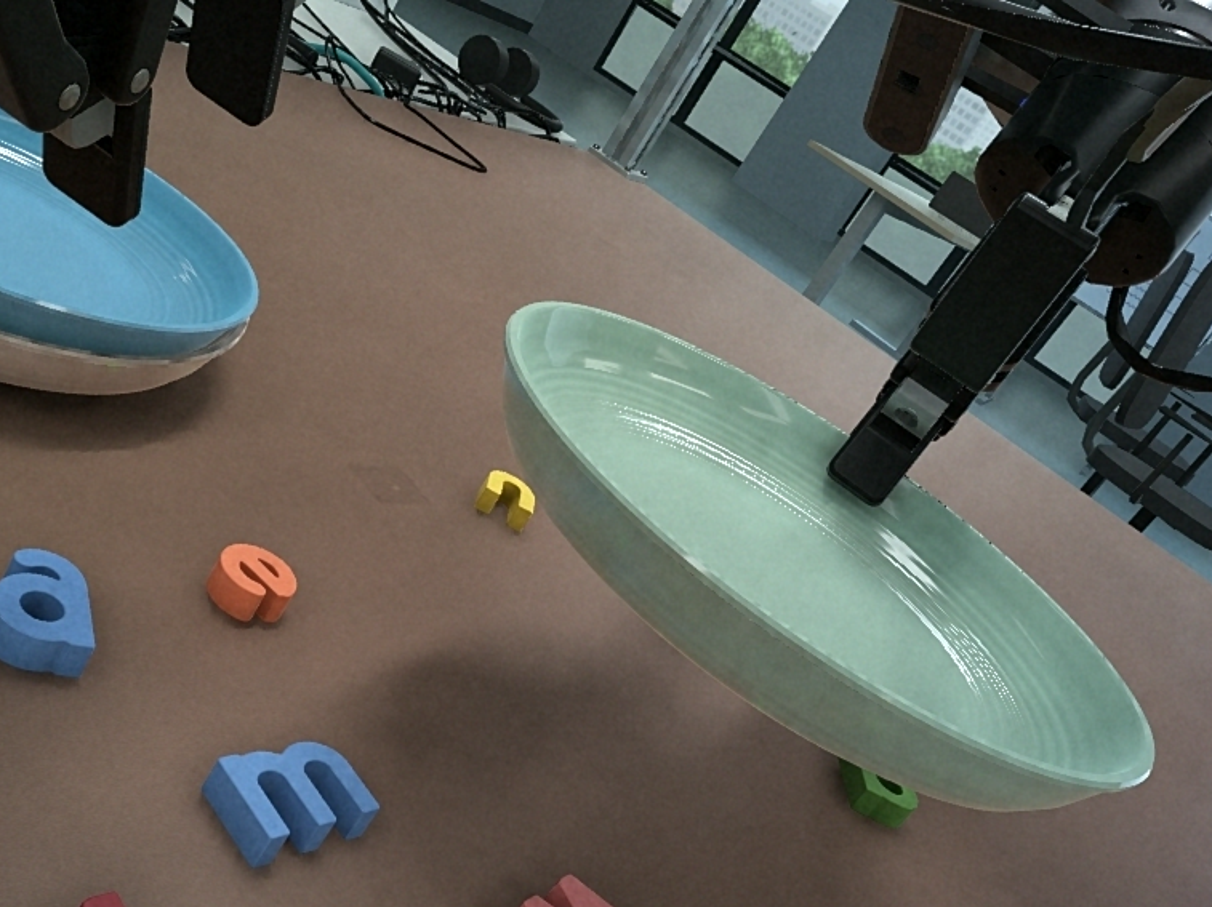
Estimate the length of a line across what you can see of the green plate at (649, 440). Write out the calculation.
True size: about 16.4 cm
Edges: (504, 362), (1115, 791)
Size in the image = sqrt((1115 - 504)^2 + (791 - 362)^2) = 747 px
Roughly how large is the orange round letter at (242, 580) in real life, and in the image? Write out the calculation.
True size: about 2.4 cm
Edges: (214, 566), (287, 602)
Size in the image = sqrt((287 - 214)^2 + (602 - 566)^2) = 81 px
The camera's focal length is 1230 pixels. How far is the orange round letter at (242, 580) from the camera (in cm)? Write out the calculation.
Distance from the camera = focal length * true size / size in the image = 1230 * 2.4 / 81 = 36.4 cm
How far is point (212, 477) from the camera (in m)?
0.421
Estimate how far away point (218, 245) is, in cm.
50.5
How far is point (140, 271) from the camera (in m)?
0.493
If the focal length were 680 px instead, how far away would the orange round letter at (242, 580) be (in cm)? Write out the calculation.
Distance from the camera = focal length * true size / size in the image = 680 * 2.4 / 81 = 20.1 cm
